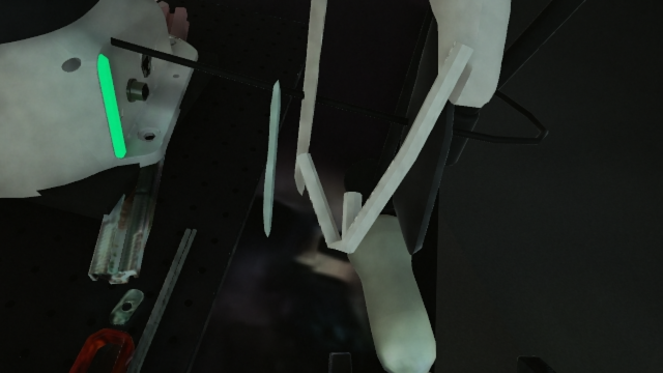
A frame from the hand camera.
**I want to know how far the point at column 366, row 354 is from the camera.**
11.8 inches

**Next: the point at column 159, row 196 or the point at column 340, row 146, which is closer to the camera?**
the point at column 159, row 196

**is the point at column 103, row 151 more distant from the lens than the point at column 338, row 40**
nope

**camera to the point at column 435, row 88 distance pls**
7.8 inches

